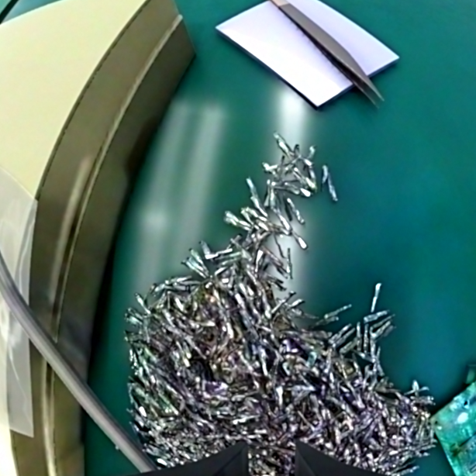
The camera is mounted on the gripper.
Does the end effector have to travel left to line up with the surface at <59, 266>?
yep
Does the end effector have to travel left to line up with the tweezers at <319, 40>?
nope
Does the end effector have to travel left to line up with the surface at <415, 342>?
nope
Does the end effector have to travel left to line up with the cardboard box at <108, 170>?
yep
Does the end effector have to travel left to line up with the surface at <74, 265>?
yep
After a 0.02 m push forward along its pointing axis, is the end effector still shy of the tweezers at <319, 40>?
yep
